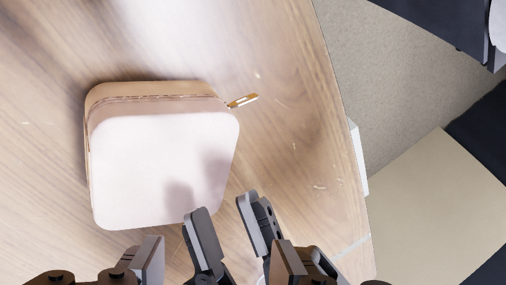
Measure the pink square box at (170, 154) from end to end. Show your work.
Real size ≈ 9.9 cm
Edge pixels: (85, 157), (233, 152)
Size in the image = sqrt((233 - 85)^2 + (157 - 152)^2) = 148 px
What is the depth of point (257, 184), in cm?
35.9
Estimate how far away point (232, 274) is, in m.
0.454
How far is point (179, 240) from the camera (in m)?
0.375
